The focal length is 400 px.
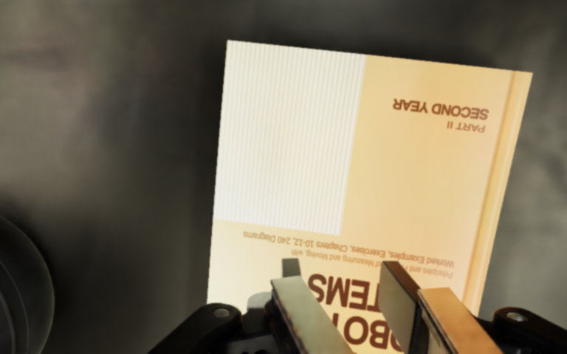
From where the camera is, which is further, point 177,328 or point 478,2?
point 478,2

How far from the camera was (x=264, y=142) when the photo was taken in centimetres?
26.0

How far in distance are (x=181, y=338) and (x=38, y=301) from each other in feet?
0.799

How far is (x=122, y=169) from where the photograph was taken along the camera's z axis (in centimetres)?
31.6

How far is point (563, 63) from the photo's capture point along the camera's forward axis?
27.5 centimetres

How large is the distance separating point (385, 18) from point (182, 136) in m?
0.172

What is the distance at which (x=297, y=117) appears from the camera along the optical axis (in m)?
0.255

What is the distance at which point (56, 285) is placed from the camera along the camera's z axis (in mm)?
342

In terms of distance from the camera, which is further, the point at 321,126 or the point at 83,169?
the point at 83,169

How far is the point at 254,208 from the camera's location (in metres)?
0.269

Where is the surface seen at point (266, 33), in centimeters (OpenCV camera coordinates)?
(-1.2, -10.4, 28.7)

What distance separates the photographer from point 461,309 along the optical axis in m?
0.104

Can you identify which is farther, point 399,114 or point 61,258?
point 61,258

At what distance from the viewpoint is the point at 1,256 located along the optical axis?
26.9cm

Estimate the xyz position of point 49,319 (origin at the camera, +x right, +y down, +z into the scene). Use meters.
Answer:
(-0.179, 0.110, 0.304)

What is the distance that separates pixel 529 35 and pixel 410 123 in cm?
11.2

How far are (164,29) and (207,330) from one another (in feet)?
0.818
